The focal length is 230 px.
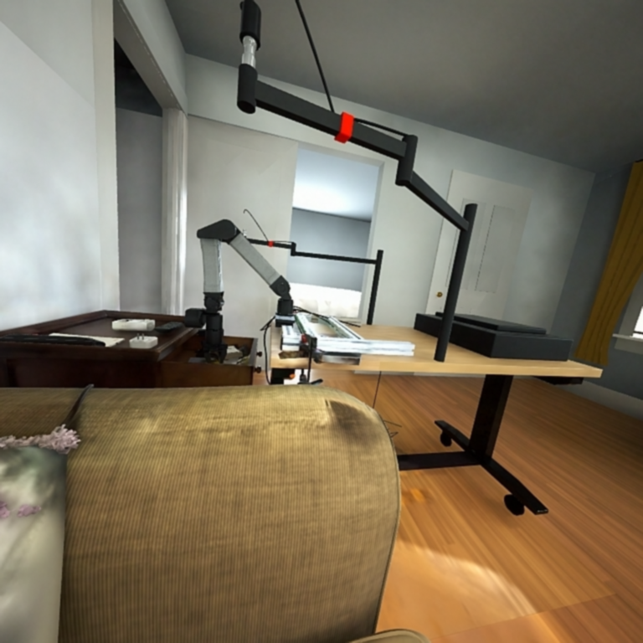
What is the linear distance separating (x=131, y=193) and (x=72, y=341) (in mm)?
1844

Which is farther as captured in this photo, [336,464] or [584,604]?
[584,604]

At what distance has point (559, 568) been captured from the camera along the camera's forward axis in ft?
2.80

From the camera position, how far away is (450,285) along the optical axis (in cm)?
69.5

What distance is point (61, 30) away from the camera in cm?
77.6

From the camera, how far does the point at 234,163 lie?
1.93 m

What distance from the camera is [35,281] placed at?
0.76 m

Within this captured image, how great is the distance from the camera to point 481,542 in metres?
0.91

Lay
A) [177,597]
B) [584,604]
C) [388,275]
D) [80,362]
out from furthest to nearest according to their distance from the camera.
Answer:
[388,275] → [584,604] → [80,362] → [177,597]

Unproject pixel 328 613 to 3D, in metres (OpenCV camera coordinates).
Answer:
(0.010, 0.400, 0.322)

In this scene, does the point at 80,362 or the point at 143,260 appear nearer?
the point at 80,362

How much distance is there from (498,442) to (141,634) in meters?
1.96

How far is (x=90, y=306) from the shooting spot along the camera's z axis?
1003 mm

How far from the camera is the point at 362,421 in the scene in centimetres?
37.9

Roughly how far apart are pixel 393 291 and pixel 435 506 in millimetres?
1780

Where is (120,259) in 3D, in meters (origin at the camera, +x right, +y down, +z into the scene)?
(-1.650, -0.504, 1.926)

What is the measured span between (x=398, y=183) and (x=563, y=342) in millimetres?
954

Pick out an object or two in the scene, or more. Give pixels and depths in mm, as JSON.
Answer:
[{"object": "white rectangular box", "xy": [138, 326], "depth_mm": 850}]
